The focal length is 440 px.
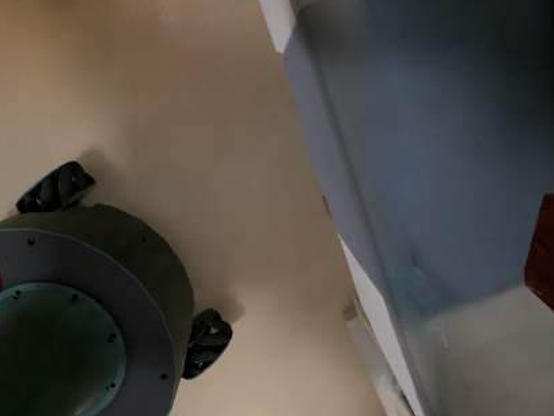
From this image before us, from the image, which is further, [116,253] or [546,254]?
[116,253]

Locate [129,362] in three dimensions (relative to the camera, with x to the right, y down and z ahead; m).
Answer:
(-0.240, 0.250, 0.727)

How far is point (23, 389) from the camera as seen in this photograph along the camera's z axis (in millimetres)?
531

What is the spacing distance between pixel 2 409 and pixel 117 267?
9.57 inches

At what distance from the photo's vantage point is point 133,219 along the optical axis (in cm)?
87.0

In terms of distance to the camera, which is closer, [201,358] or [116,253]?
[116,253]

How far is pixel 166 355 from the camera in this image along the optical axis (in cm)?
72.6

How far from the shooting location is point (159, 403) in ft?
2.443

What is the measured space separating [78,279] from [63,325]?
0.241 feet

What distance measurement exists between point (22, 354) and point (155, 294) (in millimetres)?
205

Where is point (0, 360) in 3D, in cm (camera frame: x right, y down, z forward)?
(-34.2, 18.9, 54.9)

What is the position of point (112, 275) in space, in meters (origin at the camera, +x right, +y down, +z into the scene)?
(-0.259, 0.105, 0.693)

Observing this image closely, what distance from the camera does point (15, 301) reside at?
2.214ft

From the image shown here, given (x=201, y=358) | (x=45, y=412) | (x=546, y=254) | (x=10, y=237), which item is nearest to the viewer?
(x=546, y=254)

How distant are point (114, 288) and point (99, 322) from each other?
0.056m

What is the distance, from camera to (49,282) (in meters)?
0.684

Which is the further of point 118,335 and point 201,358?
point 201,358

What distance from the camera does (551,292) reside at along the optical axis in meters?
0.069

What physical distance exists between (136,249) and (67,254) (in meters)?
0.119

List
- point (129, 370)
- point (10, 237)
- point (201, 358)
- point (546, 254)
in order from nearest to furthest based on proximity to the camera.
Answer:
point (546, 254) < point (10, 237) < point (129, 370) < point (201, 358)

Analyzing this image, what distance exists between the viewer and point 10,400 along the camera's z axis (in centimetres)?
50.9

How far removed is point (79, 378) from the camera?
2.066 ft

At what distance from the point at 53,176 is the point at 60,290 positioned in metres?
0.242
